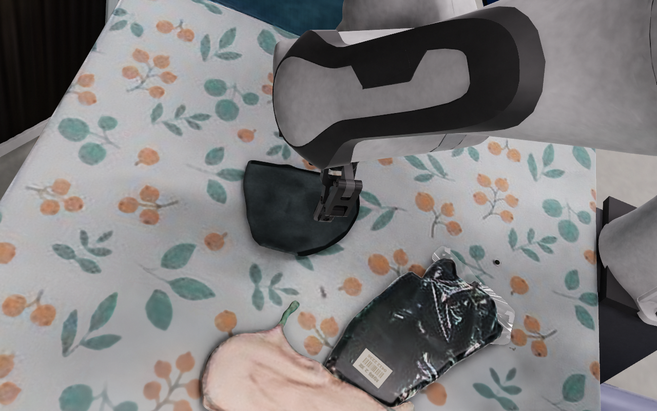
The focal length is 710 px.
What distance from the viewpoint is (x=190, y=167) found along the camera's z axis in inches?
32.93

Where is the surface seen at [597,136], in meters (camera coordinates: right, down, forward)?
(0.131, -0.033, 0.347)

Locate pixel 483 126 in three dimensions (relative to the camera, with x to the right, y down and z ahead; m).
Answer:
(0.080, -0.041, 0.368)

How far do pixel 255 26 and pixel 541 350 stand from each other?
57.1cm

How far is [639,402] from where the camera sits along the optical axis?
1239 millimetres

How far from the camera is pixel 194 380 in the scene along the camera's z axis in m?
0.70

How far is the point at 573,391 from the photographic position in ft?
2.67

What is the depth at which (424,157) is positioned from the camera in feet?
3.12

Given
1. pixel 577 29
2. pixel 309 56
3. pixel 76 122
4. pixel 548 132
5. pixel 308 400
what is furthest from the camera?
pixel 76 122

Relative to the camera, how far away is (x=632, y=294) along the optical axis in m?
0.90

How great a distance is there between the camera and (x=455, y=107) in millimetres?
375

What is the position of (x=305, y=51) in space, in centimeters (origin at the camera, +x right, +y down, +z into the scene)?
(-1.6, -10.6, 49.2)

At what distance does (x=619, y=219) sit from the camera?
0.94m

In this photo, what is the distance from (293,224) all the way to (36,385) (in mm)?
316

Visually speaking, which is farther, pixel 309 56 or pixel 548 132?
pixel 309 56

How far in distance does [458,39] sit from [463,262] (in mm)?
538

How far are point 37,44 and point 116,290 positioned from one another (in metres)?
0.87

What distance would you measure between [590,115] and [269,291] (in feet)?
1.62

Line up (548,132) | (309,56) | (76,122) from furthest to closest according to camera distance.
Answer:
1. (76,122)
2. (309,56)
3. (548,132)

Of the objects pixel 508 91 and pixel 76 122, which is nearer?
pixel 508 91

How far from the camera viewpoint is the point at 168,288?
0.74 metres

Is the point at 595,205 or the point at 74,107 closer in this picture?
the point at 74,107

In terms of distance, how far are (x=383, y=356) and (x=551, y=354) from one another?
8.56 inches
